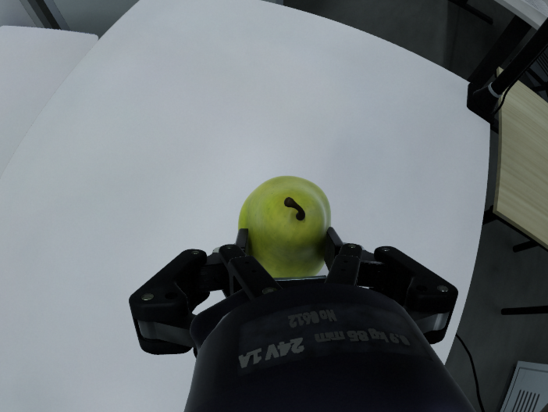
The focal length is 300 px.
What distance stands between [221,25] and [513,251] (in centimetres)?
157.3

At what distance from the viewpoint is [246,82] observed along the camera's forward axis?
0.45 meters

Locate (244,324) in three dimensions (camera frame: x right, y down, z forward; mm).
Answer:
(-7, 28, 66)

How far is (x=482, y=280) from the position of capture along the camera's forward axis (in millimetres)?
1104

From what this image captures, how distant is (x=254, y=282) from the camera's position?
114mm

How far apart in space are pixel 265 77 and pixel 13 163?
1.602ft

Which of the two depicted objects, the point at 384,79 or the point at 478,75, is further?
the point at 478,75

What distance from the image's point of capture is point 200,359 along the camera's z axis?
0.07 m

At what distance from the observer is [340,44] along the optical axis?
482 millimetres

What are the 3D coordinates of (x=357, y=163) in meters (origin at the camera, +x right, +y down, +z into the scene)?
(0.119, -0.060, 0.408)

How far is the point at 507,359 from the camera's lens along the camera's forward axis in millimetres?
985

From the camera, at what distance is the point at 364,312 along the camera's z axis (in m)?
0.06

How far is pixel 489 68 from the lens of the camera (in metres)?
1.05

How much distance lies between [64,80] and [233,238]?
1.560ft

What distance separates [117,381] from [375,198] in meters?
0.43

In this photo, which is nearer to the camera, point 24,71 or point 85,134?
point 85,134

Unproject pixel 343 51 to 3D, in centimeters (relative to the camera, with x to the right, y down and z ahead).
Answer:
(12.6, -27.8, 47.7)

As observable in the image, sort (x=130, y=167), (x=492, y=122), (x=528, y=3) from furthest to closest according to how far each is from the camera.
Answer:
(x=528, y=3) > (x=492, y=122) > (x=130, y=167)

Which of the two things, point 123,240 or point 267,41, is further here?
point 267,41

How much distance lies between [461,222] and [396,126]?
18.1 centimetres

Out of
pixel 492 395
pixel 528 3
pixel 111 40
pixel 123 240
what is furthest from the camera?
pixel 492 395

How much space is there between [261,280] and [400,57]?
0.54m

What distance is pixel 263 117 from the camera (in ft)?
1.40
